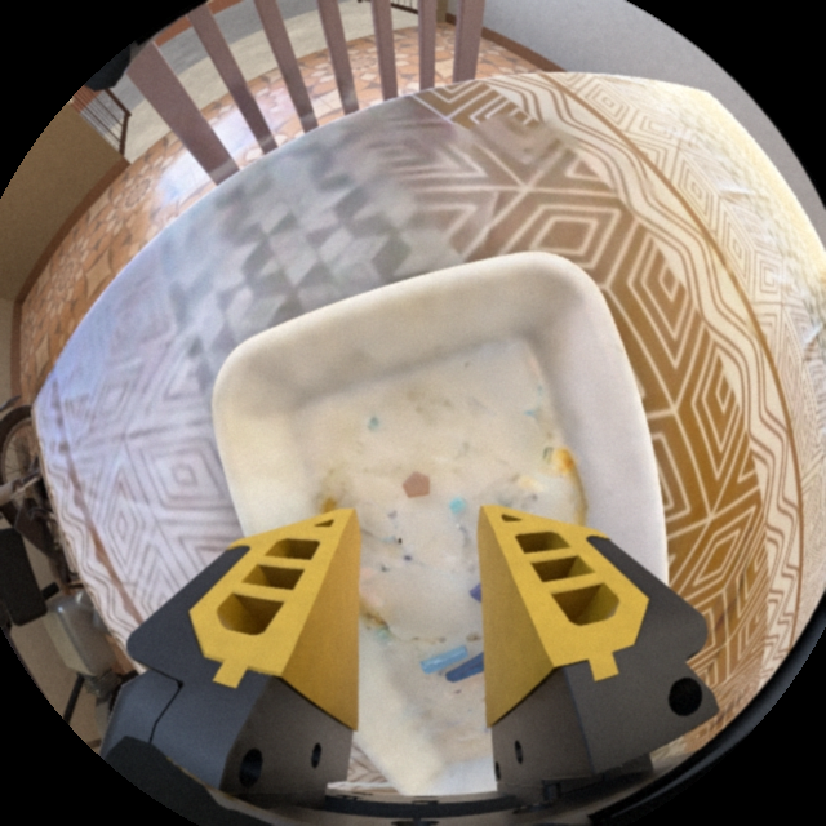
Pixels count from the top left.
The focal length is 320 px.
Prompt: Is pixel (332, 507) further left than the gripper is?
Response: Yes

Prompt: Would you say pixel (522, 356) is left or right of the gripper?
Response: Right for pixel (522, 356).

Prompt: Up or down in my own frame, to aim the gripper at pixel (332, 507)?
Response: Go down.

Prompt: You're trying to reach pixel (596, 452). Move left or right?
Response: Going by the photo, right.

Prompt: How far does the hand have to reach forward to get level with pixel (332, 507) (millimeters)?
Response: Pixel (332, 507) is 20 mm ahead.

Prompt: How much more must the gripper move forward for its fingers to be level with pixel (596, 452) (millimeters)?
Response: About 23 mm, forward only.

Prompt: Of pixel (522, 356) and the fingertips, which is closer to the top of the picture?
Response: Pixel (522, 356) is closer to the top edge than the fingertips.

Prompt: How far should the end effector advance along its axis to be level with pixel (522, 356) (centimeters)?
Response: About 4.9 cm.

